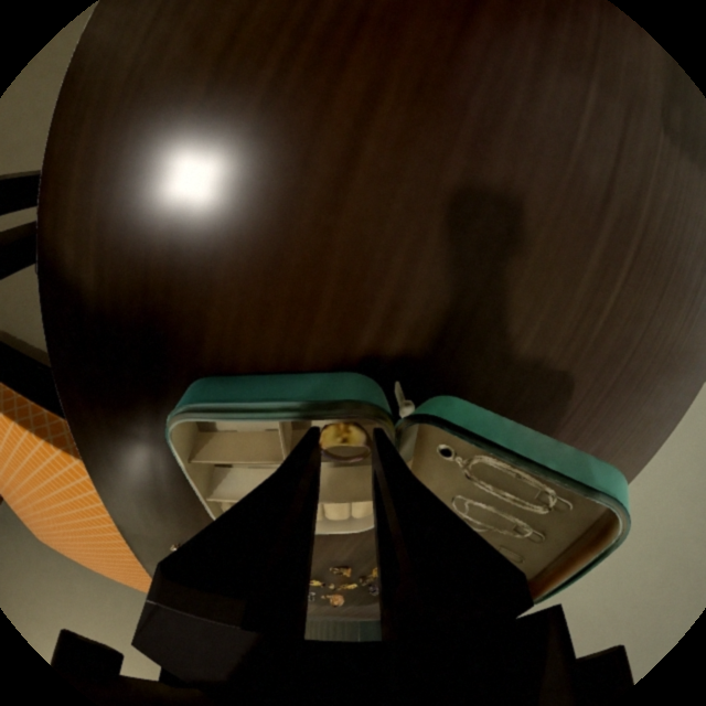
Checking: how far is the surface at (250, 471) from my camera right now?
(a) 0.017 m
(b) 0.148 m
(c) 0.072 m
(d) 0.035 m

b

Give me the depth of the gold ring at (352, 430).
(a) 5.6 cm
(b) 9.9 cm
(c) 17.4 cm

b

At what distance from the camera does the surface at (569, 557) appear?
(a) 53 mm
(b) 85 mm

b

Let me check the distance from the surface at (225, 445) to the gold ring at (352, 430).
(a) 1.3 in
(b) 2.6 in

b

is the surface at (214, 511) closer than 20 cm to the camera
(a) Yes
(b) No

a

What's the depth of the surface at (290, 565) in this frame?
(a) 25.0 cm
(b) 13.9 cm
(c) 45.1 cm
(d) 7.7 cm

d

